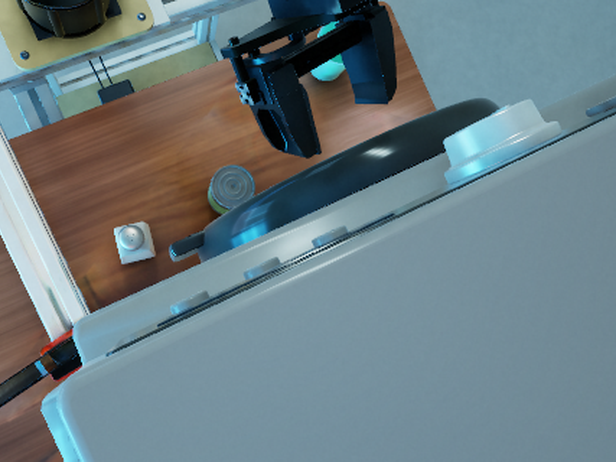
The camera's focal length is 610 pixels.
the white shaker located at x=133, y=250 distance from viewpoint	571 millimeters
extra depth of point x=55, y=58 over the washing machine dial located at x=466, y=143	341 millimeters
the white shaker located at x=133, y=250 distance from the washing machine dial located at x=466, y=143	400 millimeters
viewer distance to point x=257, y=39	274 millimeters
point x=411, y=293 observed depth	188 millimeters
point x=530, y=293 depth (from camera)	197 millimeters
